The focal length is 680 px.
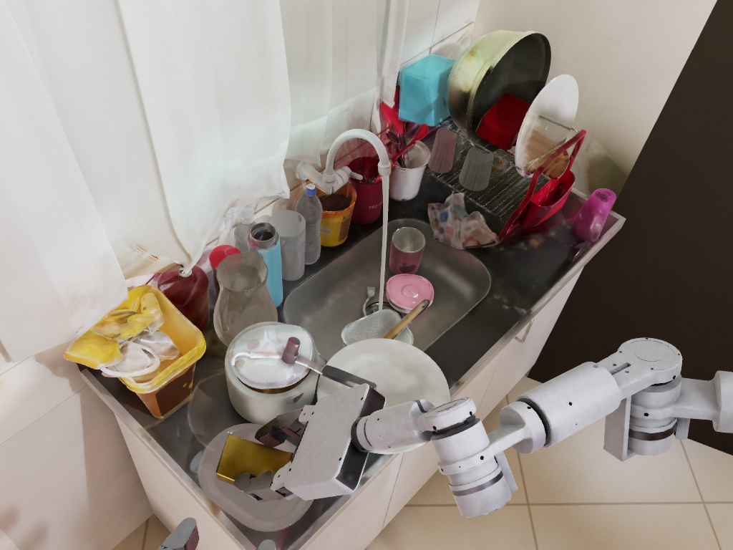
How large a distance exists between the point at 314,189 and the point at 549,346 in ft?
3.790

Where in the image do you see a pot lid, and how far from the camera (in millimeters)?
(254, 371), 1217 millimeters

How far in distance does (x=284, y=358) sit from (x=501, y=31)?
0.850m

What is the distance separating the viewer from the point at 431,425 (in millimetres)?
814

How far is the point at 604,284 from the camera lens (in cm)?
194.7

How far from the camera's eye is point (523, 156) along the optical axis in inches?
60.11

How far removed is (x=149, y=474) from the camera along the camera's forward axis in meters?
1.637

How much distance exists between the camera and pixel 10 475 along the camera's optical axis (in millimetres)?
1367

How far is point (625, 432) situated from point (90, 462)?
1.180 metres

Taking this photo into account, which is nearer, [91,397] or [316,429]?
[316,429]

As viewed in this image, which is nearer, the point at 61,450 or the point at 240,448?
the point at 240,448

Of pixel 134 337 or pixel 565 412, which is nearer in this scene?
pixel 565 412

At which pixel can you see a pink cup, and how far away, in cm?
(406,239), 168.6 cm

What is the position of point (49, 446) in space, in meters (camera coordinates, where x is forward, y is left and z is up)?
(1.410, 0.652, -0.353)

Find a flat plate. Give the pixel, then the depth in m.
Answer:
(556, 116), 1.556 m

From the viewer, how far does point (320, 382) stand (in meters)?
1.316

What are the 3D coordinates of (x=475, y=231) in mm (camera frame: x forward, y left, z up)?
(1625, -259, 103)

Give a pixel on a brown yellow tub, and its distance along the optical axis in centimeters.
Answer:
(154, 362), 123.5 centimeters

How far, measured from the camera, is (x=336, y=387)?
1.320m

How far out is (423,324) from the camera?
1.604m

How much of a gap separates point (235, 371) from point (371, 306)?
0.487m
